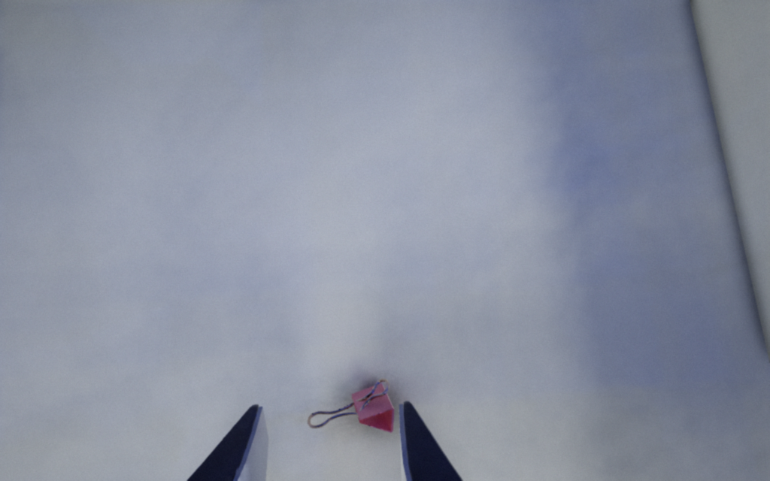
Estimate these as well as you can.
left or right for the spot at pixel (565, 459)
Right.

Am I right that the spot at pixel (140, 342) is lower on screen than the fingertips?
No.

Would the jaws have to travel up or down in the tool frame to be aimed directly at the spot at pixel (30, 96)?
Up.

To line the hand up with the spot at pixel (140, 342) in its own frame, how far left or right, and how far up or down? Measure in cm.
6.3 cm to the left and 2.0 cm down.

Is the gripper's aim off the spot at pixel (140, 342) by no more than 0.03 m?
No.

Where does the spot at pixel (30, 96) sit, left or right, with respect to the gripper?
Left.

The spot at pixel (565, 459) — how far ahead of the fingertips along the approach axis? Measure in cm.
2.8 cm.

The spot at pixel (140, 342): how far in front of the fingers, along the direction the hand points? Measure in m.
0.056 m.

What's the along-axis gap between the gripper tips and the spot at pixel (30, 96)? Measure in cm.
11.0 cm.

